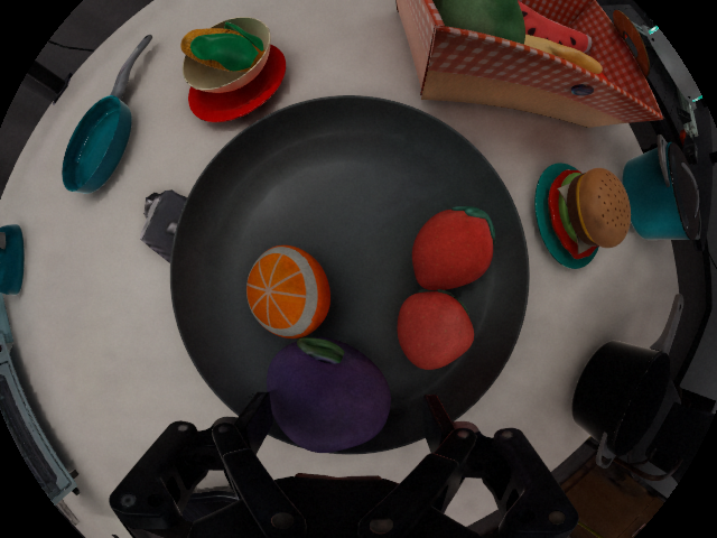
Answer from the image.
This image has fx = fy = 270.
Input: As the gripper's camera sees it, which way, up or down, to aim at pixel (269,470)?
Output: down
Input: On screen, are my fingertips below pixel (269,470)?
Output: no
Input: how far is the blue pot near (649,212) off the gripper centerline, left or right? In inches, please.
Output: 12.9 in right
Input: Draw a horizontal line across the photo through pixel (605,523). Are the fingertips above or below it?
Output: above
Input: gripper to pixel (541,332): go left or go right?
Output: right
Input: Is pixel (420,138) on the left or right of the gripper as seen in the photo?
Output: right
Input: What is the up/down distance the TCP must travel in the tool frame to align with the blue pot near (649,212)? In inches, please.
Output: 5.5 in up
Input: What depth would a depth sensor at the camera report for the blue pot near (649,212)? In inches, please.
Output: 6.3 in
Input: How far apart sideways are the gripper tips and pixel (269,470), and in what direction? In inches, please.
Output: 3.1 in left
